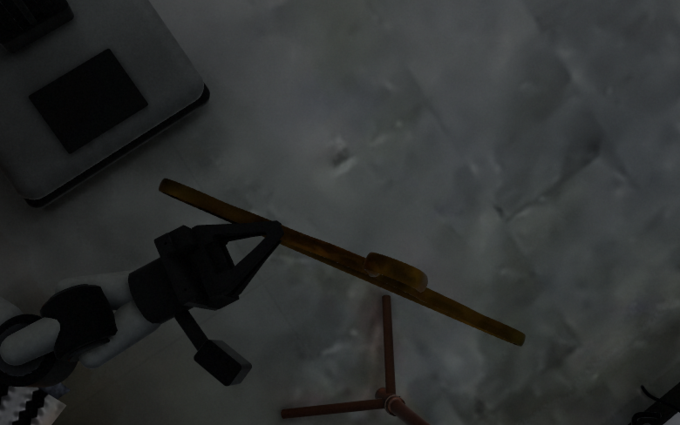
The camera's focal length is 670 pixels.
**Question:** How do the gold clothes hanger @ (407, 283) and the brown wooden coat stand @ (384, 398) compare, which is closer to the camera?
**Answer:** gold clothes hanger

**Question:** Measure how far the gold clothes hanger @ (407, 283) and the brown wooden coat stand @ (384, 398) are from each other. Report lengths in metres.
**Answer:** 1.12

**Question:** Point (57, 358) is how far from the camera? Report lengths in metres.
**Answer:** 0.59

